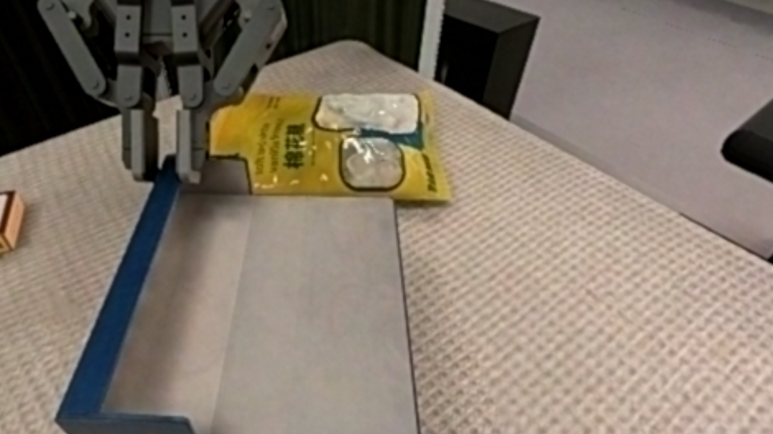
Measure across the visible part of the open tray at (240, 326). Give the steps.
Real span ≈ 14.2 cm
Opposite edges: (103, 302), (406, 304)
Span in pixels = sqrt((406 - 103)^2 + (304 - 302)^2) = 303 px
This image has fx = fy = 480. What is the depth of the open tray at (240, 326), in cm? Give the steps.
Distance = focal length * real span / span in pixels = 480 * 14.2 / 303 = 22.5 cm
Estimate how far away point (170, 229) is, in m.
0.283
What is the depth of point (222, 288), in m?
0.253
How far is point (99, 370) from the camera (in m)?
0.187
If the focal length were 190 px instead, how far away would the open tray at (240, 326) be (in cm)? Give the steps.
Distance = focal length * real span / span in pixels = 190 * 14.2 / 303 = 8.9 cm
